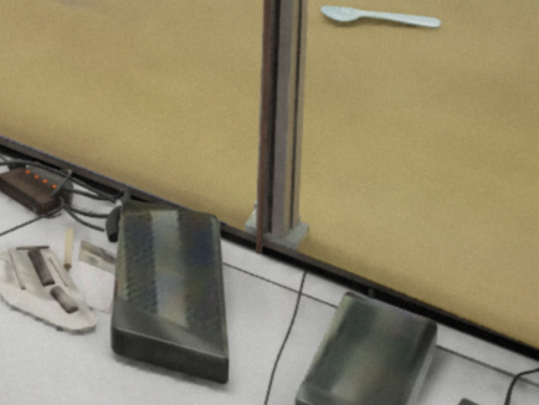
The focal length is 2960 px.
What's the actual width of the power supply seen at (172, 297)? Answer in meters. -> 0.13
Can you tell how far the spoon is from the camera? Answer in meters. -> 3.98
